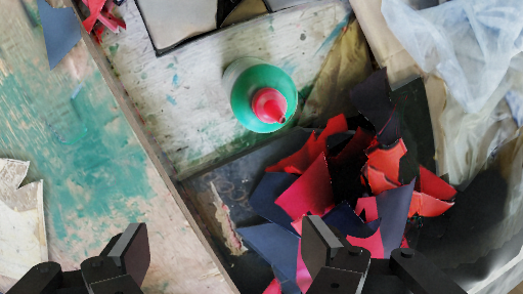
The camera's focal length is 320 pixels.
Hey, is the pale sharpening stone at <170, 21> within 100 millimetres of your fingertips right now? Answer: no
Does the end effector need a leftward or rightward shift to align with the blue-grey offcut at <60, 37>? Answer: left
Must the end effector translate rightward to align with pixel <431, 138>? Answer: yes
With 50 millimetres more along my pointing direction, would I still be short of the blue-grey offcut at <60, 37>? Answer: yes
wrist view, how much up or down to line the jaws with the blue-grey offcut at <60, 37> (mm)? Digits only. Count down as positive. Answer: -121
how far do the fingers have to go forward to get to pixel <431, 138>
Give it in mm. Digits only. Answer: 179
